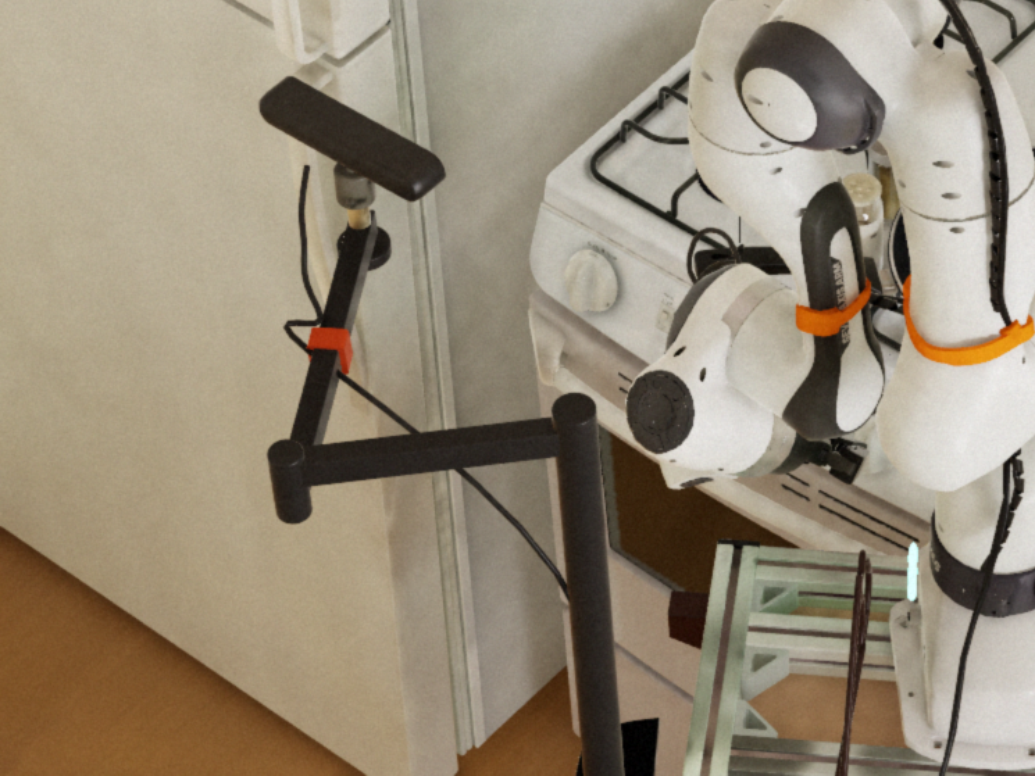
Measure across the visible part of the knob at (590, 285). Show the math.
Actual size ≈ 5.9 cm
Edge pixels: (588, 250), (592, 310)
Size in the image = √((592 - 588)² + (310 - 250)²) = 60 px
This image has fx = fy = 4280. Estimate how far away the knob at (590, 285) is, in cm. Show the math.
Distance from the camera = focal length × actual size / size in the image = 4280 × 5.9 / 60 = 420.9 cm
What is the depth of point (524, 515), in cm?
457.5
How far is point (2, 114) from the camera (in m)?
4.368
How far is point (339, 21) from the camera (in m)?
3.834
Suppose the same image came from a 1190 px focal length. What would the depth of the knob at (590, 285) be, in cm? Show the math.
Distance from the camera = focal length × actual size / size in the image = 1190 × 5.9 / 60 = 117.0 cm
